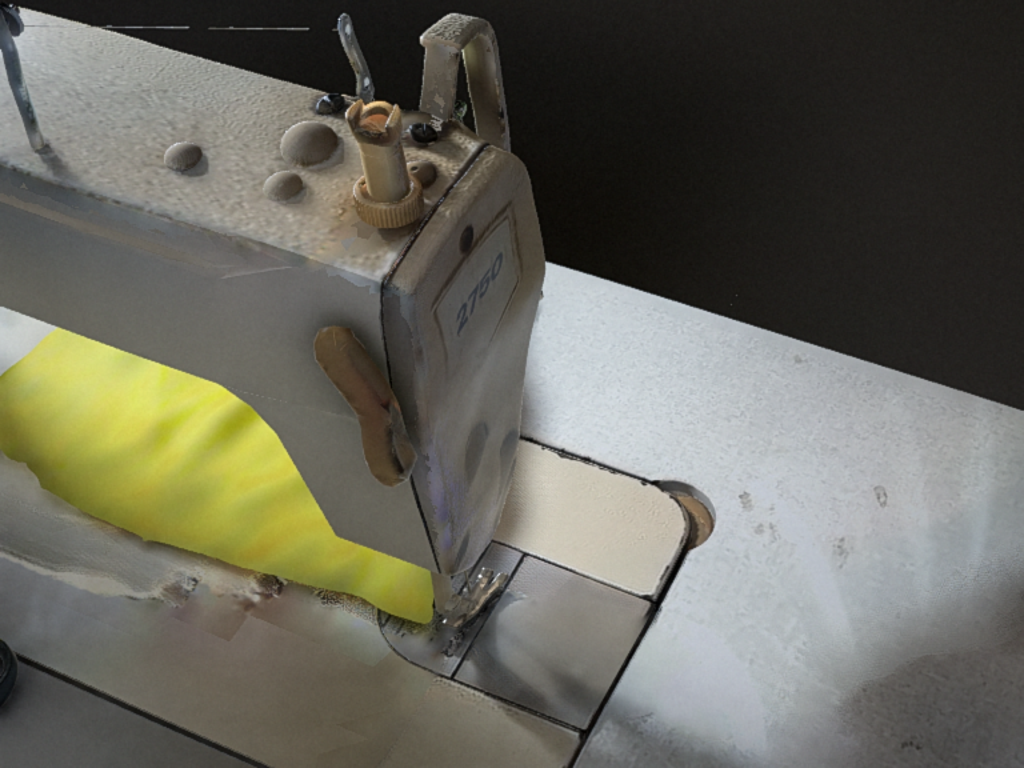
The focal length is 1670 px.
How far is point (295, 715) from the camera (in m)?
0.639
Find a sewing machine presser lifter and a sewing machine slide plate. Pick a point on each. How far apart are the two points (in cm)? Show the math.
Sewing machine presser lifter: at (378, 442), depth ≈ 50.0 cm
Sewing machine slide plate: at (587, 623), depth ≈ 66.0 cm
Gap in the image plane ≈ 10.4 cm
Depth gap = 66.0 - 50.0 = 16.0 cm
Total distance = sqrt(gap in the image plane^2 + depth gap^2) = sqrt(10.4^2 + 16.0^2) = 19.1 cm
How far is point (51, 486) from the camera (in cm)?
71.7
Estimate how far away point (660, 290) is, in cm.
186.7
